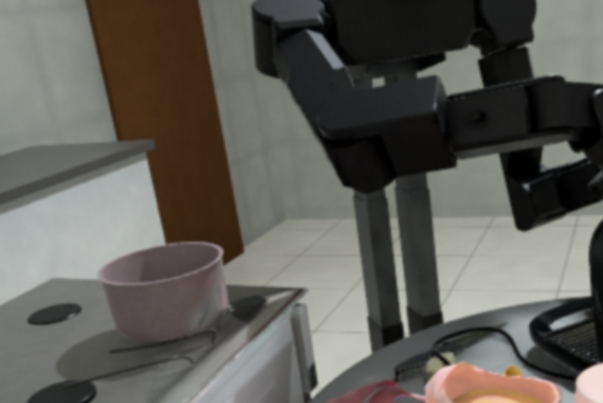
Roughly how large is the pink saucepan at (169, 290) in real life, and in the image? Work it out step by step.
True span ≈ 14.6 cm
Edges: (108, 303), (225, 280)
Apparent span = √((225 - 108)² + (303 - 280)²) = 119 px
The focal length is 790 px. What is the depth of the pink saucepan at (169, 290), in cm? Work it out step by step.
Distance from the camera = focal length × true span / apparent span = 790 × 14.6 / 119 = 96.9 cm
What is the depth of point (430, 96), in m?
0.991
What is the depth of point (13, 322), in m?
1.138
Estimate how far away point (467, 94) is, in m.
1.010
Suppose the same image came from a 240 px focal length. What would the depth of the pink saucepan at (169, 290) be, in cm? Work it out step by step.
Distance from the camera = focal length × true span / apparent span = 240 × 14.6 / 119 = 29.4 cm
